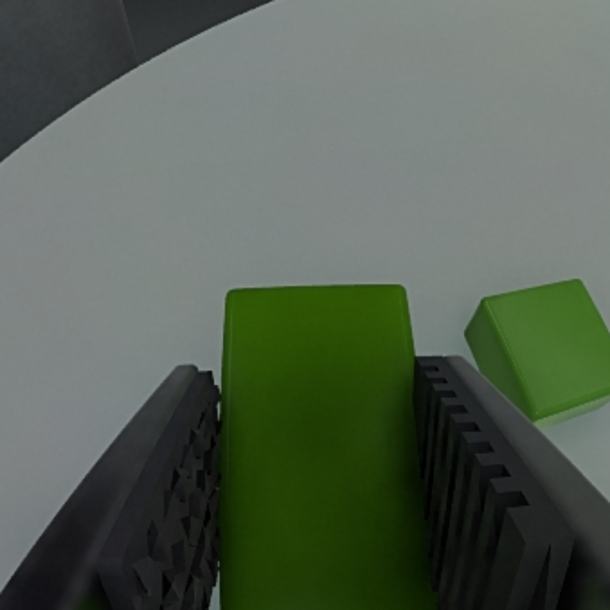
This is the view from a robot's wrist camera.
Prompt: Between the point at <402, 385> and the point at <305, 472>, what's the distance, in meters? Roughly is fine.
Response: 0.02 meters

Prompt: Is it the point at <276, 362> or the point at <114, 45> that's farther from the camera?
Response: the point at <114, 45>

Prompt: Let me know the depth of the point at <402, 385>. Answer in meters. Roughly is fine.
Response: 0.07 meters

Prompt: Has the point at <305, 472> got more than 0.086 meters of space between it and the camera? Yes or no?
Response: no

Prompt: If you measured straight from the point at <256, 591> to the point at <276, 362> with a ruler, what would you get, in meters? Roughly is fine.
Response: 0.03 meters

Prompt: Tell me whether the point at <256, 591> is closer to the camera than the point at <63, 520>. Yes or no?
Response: no

